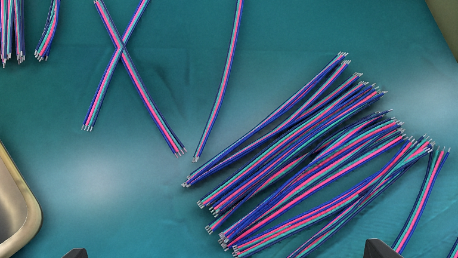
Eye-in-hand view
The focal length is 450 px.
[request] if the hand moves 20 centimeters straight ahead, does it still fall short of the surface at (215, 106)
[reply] no
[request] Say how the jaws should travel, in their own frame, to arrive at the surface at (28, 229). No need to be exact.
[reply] left by 8 centimeters, down by 5 centimeters and forward by 7 centimeters
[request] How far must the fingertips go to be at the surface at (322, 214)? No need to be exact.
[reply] 10 centimeters
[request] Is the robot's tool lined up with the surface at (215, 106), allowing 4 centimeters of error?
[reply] yes
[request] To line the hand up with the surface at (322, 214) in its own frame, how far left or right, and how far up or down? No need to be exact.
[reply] right by 4 centimeters and down by 5 centimeters
